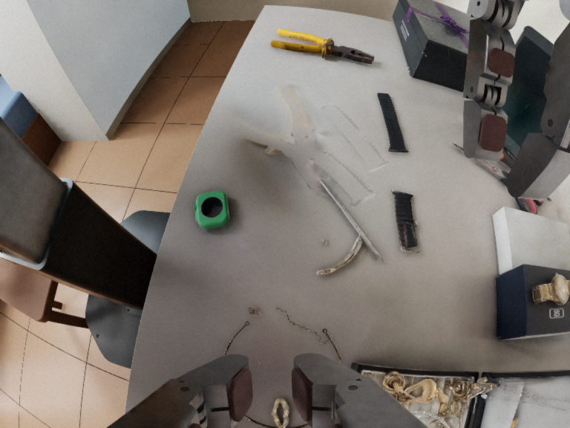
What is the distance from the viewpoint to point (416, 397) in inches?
9.11

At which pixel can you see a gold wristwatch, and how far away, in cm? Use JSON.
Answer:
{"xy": [557, 293], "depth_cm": 22.3}

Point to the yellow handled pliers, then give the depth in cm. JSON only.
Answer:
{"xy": [352, 53], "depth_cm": 48.3}

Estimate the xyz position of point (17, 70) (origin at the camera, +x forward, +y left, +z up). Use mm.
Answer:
(819, 1351, 725)

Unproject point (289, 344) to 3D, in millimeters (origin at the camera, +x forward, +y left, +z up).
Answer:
(277, -5, -139)

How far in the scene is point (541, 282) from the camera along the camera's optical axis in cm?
24.3

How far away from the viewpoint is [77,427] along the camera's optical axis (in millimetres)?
720

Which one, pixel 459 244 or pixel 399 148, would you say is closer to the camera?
pixel 459 244

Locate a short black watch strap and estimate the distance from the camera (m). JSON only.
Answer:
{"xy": [407, 224], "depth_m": 0.332}

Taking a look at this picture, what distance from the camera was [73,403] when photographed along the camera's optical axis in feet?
2.520

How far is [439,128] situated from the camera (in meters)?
0.416

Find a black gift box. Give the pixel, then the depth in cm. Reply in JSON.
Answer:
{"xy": [430, 71], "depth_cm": 45.1}

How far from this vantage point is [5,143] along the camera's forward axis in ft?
0.647

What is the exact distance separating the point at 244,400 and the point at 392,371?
0.167 metres

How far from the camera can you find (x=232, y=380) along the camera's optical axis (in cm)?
13.7

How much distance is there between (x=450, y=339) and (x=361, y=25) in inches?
26.78

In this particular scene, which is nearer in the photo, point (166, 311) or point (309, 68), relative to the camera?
point (166, 311)

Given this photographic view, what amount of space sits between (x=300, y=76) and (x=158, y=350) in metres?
0.475

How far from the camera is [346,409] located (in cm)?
9.9

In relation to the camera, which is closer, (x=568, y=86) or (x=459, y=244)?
(x=568, y=86)

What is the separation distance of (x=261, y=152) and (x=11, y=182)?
335mm
